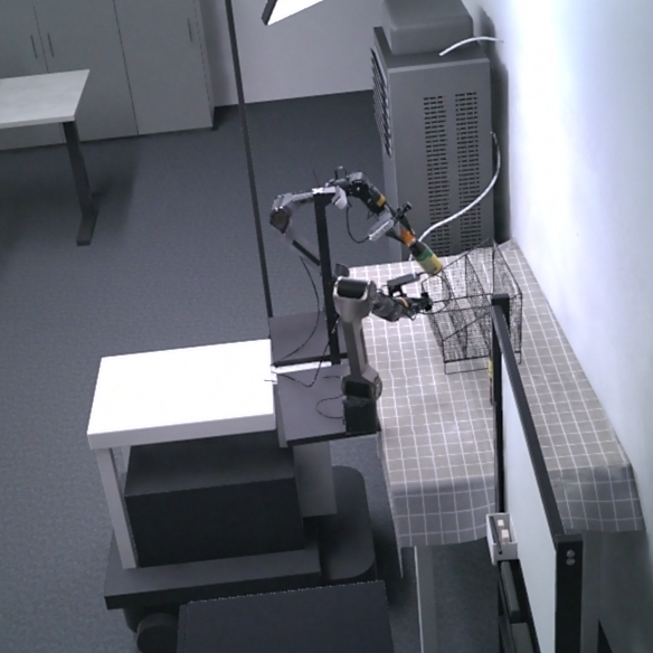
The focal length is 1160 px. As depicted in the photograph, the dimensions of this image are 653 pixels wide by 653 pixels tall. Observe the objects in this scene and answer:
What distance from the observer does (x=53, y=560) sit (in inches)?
155.13

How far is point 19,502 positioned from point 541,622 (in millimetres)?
2480

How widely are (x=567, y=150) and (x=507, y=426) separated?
938 millimetres

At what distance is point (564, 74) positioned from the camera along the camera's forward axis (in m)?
3.10

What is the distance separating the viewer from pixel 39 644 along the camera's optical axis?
11.851 ft

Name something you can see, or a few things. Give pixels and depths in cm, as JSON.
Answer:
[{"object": "black wire rack", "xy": [460, 325], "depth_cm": 336.2}]

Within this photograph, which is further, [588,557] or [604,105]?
[588,557]

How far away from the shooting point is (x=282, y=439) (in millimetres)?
3471

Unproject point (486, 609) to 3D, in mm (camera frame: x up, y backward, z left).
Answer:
(-868, -3566, -492)

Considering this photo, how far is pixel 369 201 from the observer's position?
3.37 metres

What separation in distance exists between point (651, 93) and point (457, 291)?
4.615 ft

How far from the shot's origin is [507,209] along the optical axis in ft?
13.47

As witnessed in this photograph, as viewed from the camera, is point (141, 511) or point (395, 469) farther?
point (141, 511)

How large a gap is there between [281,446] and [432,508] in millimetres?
708

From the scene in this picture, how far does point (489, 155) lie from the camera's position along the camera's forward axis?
391.5 centimetres

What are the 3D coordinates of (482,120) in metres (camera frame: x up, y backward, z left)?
(0.687, -3.848, -0.519)

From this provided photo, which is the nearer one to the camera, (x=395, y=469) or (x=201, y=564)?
(x=395, y=469)

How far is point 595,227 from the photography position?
298.0 cm
